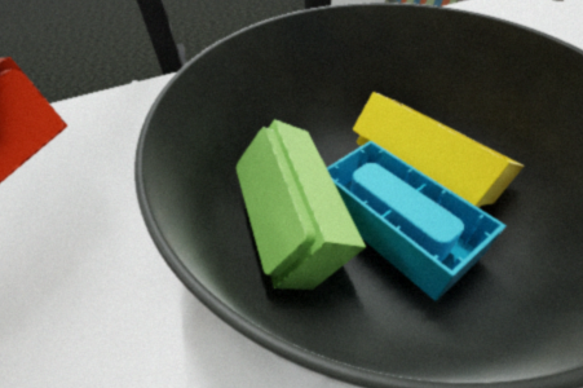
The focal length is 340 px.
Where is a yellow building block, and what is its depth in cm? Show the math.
Position in the image: (438, 158)
Edges: (424, 174), (448, 128)
Apparent size = √((448 - 424)² + (174 - 128)²) = 52 px
Actual size ≈ 2.0 cm
Depth = focal length · actual size / apparent size = 340 · 2.0 / 52 = 13.1 cm
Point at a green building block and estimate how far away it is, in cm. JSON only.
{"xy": [304, 237], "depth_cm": 10.9}
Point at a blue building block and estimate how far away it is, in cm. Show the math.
Position in the image: (376, 181)
Edges: (345, 156), (472, 265)
Apparent size = √((472 - 345)² + (265 - 156)²) = 167 px
Actual size ≈ 6.6 cm
Depth = focal length · actual size / apparent size = 340 · 6.6 / 167 = 13.4 cm
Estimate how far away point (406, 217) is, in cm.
12.7
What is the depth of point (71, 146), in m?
0.216
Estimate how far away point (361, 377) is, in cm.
6.4
